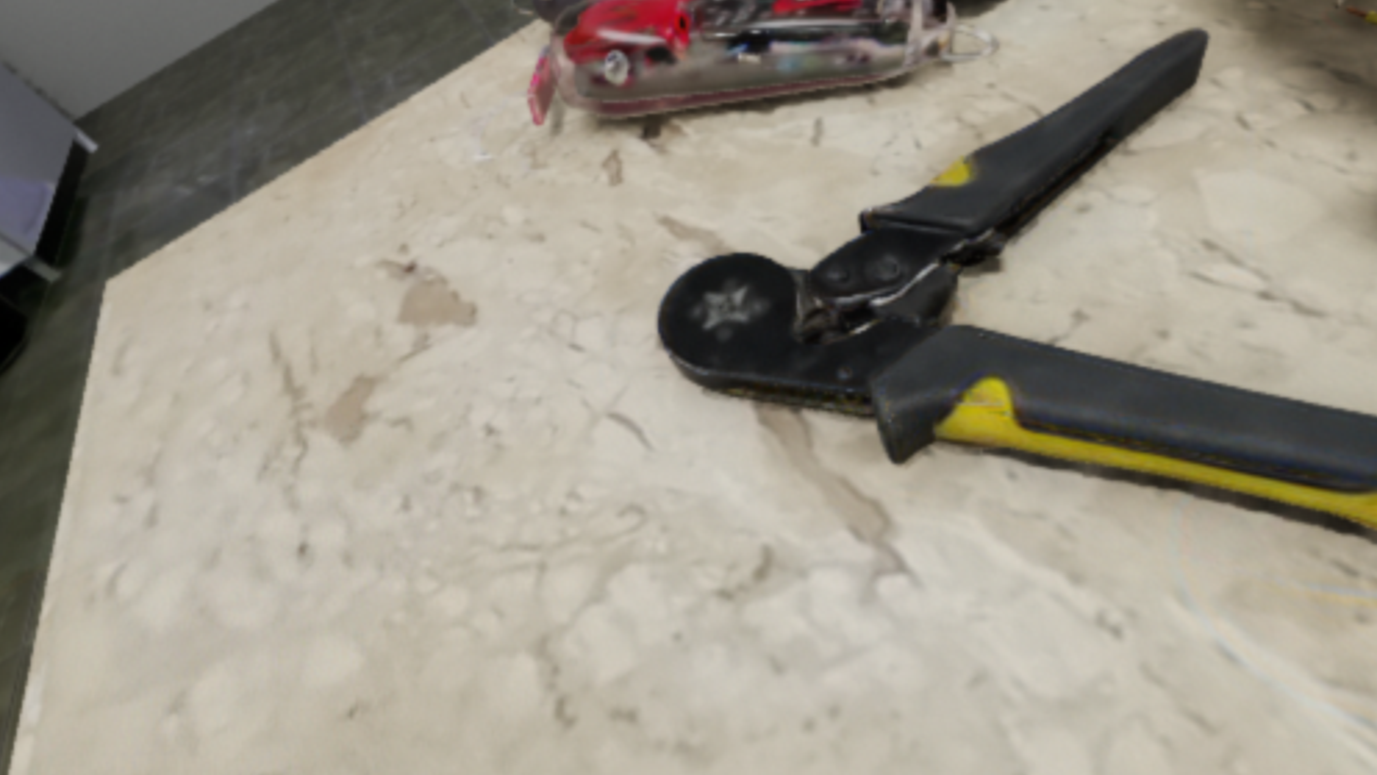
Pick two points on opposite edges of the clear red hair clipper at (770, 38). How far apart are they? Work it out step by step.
True size ≈ 16.8 cm
Opposite edges: (535, 64), (957, 19)
Apparent size = √((957 - 535)² + (64 - 19)²) = 424 px
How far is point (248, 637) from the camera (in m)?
0.198
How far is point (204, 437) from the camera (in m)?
0.259
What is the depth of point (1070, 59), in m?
0.221
